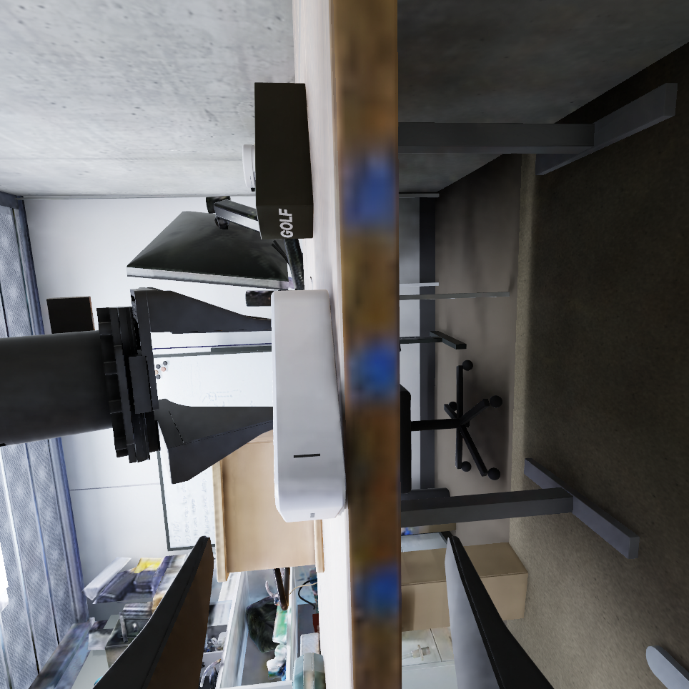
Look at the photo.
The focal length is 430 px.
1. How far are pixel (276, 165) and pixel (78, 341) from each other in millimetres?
195 mm
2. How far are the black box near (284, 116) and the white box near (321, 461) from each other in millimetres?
301 mm
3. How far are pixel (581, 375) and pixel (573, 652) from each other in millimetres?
962 mm
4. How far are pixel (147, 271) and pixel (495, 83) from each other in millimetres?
1018 mm
